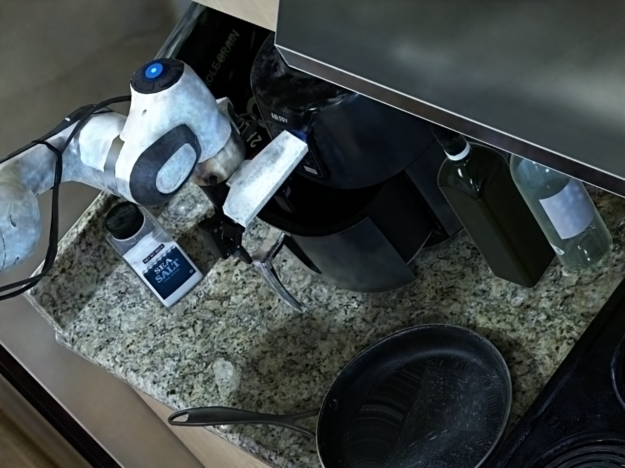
* **the bottle @ <156, 269> to the spot at pixel <26, 180> dist:** 0.48 meters.
* **the black pan @ <411, 396> to the spot at pixel <596, 441> dist:** 0.31 meters.
* **the spot at pixel <144, 62> to the spot at pixel <550, 25> dist:** 1.37 meters.
* **the spot at pixel <566, 339> to the spot at pixel <413, 169> dist:** 0.30 meters.
